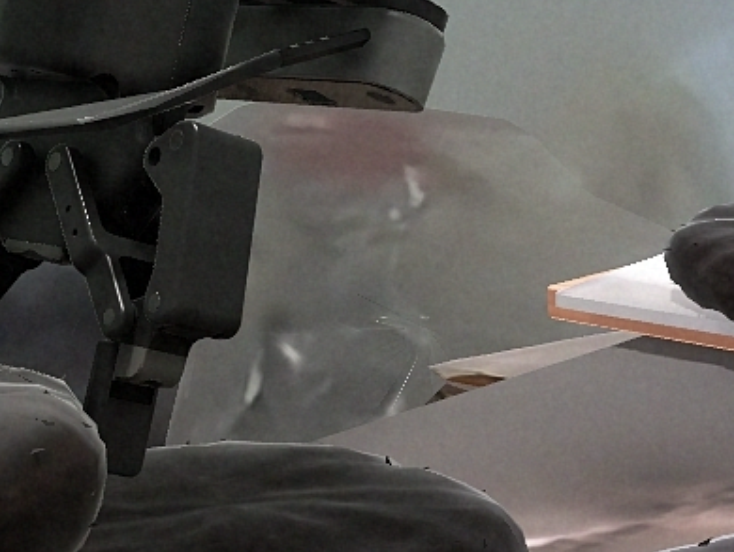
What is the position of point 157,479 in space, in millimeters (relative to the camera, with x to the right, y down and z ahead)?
(-76, 74, 814)

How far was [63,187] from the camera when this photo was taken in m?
0.667

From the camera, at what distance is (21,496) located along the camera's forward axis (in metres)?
0.571

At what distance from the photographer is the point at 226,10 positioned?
0.686 m

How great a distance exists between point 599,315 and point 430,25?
549mm

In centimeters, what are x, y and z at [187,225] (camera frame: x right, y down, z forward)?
(-5.1, -1.4, 63.1)

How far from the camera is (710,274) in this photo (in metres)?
1.111

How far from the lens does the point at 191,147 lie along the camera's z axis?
0.635 meters

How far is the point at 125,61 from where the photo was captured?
0.660 meters

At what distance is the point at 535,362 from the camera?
5.749ft

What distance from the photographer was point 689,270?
1137 millimetres

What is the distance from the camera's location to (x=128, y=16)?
661 mm

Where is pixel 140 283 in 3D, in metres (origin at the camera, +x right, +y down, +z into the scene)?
(-0.068, 0.002, 0.671)
